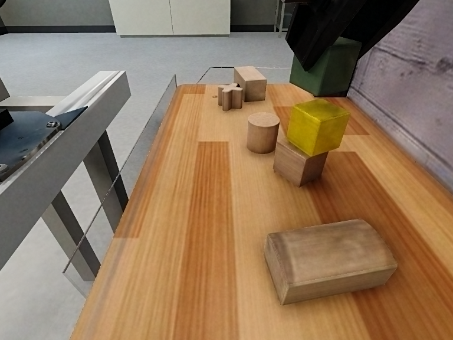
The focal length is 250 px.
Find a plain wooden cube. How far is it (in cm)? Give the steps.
Location: (290, 162)
Opposite edges: (274, 156), (322, 172)
Span in the image = √((322 - 274)² + (172 - 156)²) = 51 px
Real span ≈ 4.0 cm
Depth = focal length × real span / span in the image = 250 × 4.0 / 51 = 19.6 cm
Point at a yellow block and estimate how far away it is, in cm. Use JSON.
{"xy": [317, 130], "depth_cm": 16.1}
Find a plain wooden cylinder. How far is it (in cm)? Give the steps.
Location: (266, 133)
Opposite edges: (261, 154), (264, 112)
Span in the image = √((264 - 261)² + (154 - 112)²) = 42 px
Real span ≈ 3.9 cm
Depth = focal length × real span / span in the image = 250 × 3.9 / 42 = 23.2 cm
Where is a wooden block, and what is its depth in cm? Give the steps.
Location: (363, 262)
Opposite edges: (269, 270), (388, 247)
Span in the image = √((388 - 269)² + (270 - 247)²) = 121 px
Real span ≈ 6.0 cm
Depth = focal length × real span / span in the image = 250 × 6.0 / 121 = 12.4 cm
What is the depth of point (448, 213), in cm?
16.9
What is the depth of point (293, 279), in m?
0.112
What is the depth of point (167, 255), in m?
0.145
